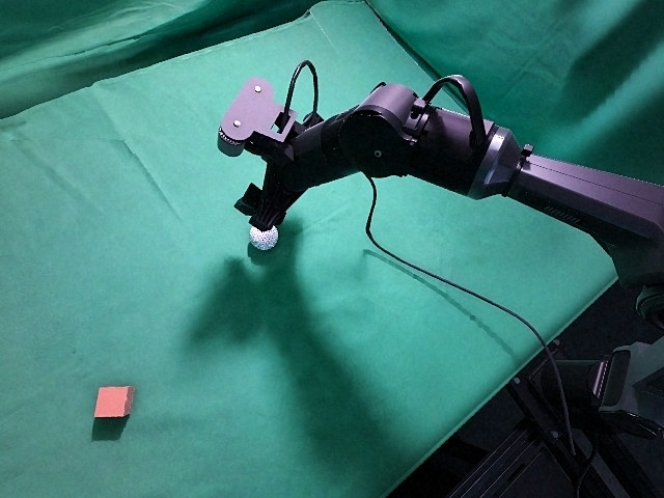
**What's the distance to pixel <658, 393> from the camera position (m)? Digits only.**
0.391

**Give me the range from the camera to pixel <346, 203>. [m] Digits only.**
0.582

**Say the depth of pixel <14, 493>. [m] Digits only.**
0.393

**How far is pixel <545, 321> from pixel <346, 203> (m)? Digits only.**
0.380

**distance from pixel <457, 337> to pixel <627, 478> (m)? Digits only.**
0.362

